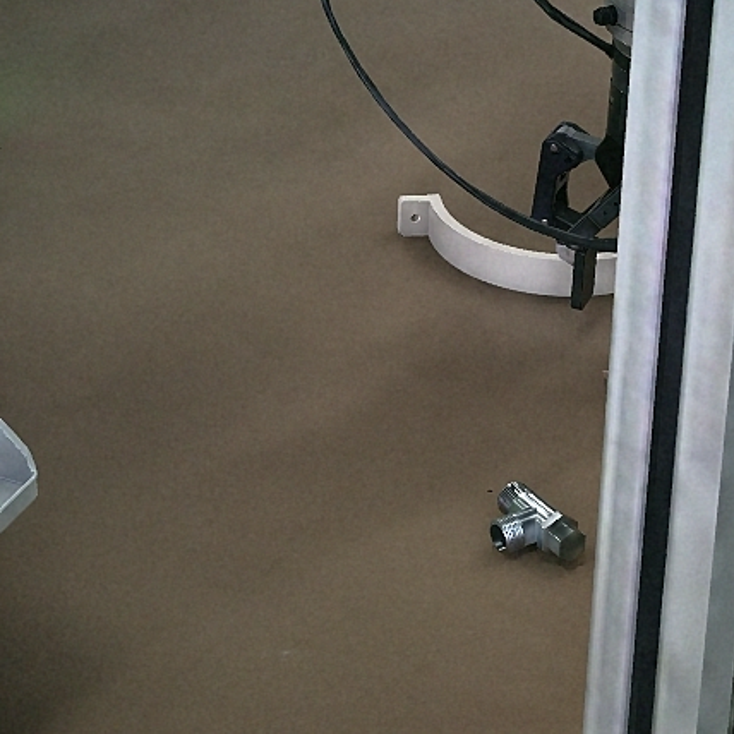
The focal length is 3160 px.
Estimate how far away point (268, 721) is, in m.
1.48
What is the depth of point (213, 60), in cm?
210.0
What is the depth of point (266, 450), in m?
1.69
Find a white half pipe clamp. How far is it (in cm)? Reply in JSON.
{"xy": [431, 210], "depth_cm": 188.8}
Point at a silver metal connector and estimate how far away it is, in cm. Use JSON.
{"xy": [558, 535], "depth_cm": 159.4}
